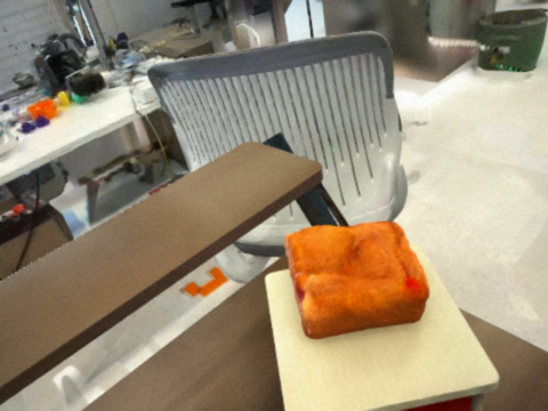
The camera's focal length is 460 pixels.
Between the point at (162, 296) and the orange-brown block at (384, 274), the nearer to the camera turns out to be the orange-brown block at (384, 274).
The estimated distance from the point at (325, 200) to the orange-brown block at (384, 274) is 25.1 centimeters.
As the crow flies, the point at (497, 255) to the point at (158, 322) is 113.2 centimeters.
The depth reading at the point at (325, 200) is 58.6 centimeters.
